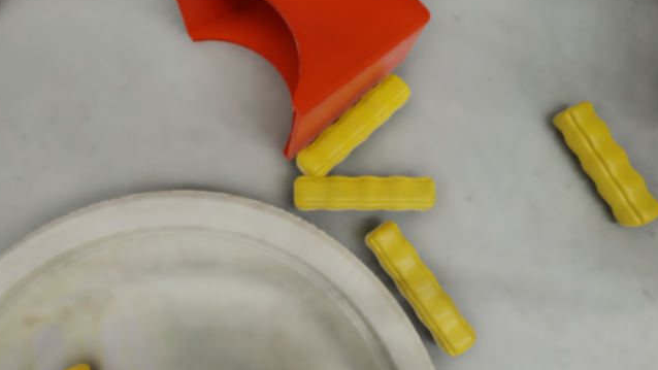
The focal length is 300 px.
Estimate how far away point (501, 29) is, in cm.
13.5
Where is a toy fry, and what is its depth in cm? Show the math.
Location: (324, 197)
Edges: (294, 192), (435, 192)
Span in pixels = 435 - 294 = 141 px
Physical span: about 5.2 cm
Distance from the camera = focal length * physical span / span in pixels = 300 * 5.2 / 141 = 11.1 cm
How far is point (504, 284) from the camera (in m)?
0.120
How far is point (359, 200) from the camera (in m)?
0.112
